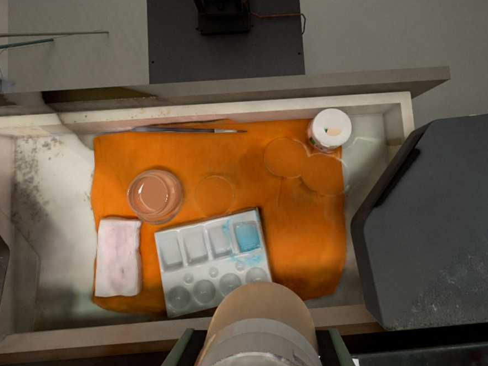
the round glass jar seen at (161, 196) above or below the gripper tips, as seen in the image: Above.
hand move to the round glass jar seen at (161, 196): Left 17.6 cm; up 5.4 cm; forward 22.5 cm.
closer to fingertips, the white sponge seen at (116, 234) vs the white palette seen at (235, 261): The white palette.
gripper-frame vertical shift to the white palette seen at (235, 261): Down 4.4 cm.
